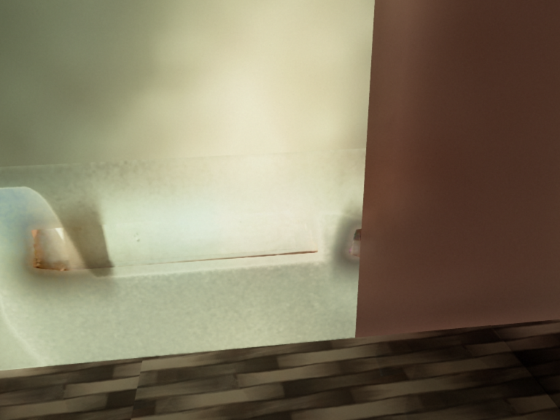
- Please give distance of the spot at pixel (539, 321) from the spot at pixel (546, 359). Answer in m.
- 0.23 m.
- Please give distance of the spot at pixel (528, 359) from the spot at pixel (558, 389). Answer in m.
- 0.15 m.
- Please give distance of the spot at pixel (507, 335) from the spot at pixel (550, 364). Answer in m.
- 0.19 m.
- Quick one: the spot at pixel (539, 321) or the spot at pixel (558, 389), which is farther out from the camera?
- The spot at pixel (539, 321).
